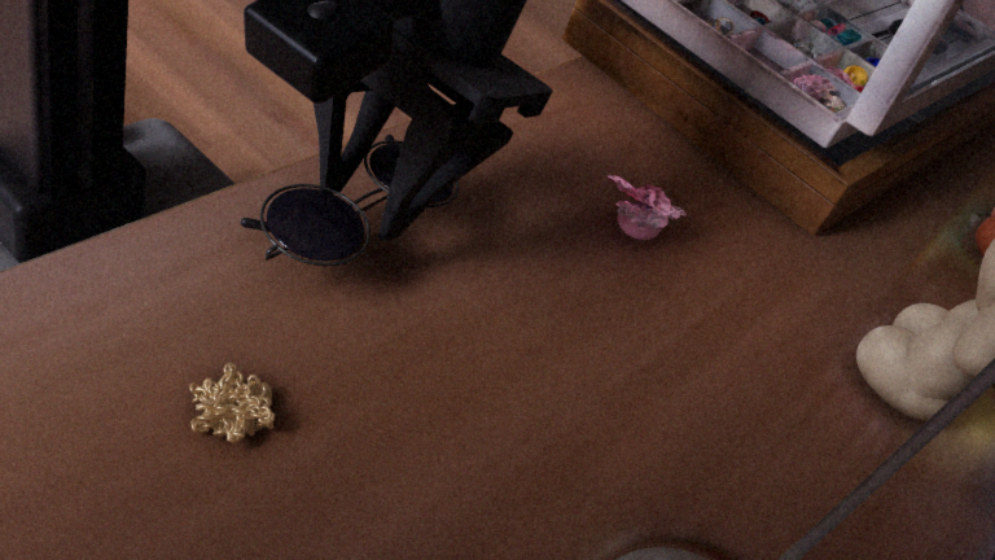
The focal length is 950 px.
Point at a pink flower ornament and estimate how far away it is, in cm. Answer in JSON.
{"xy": [645, 221], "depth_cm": 54.9}
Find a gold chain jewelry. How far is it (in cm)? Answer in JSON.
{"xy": [231, 399], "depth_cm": 39.3}
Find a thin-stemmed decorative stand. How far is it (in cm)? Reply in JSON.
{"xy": [906, 450], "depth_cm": 29.0}
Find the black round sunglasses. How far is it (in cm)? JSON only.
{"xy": [299, 218], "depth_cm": 44.9}
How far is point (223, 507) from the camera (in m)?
0.37
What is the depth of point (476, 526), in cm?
39.4
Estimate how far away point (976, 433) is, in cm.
53.5
